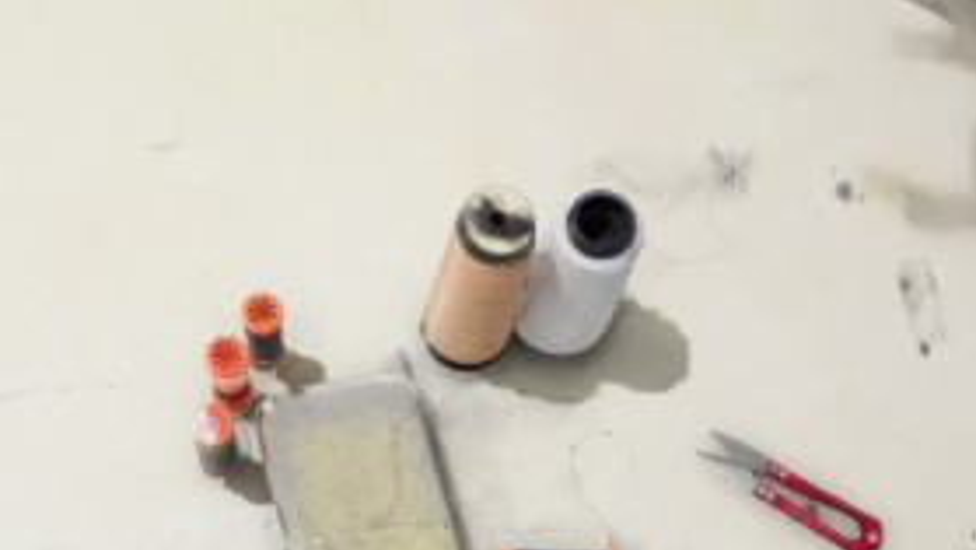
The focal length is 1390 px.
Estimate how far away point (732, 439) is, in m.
0.710
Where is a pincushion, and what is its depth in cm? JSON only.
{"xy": [383, 450], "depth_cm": 65.1}
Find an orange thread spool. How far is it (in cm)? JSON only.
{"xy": [229, 387], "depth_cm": 65.0}
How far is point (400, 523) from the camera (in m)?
0.643
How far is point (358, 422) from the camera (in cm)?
65.3
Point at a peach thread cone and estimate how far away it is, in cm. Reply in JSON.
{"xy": [467, 285], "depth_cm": 61.7}
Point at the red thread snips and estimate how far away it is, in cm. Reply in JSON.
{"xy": [799, 485], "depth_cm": 70.7}
